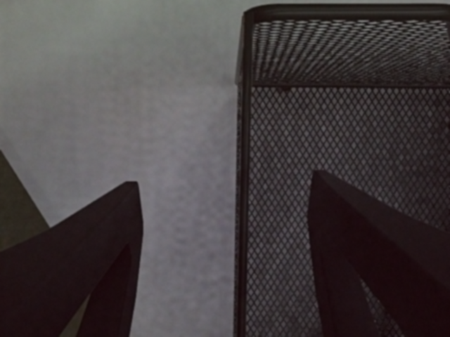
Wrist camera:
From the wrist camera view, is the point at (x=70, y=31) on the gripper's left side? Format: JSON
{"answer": true}

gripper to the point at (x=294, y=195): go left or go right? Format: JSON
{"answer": "right"}

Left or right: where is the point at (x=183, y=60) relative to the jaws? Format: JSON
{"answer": "left"}

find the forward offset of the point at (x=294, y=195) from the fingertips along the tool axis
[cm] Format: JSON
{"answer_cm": 12.7}

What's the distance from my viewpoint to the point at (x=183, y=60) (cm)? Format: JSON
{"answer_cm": 27.0}

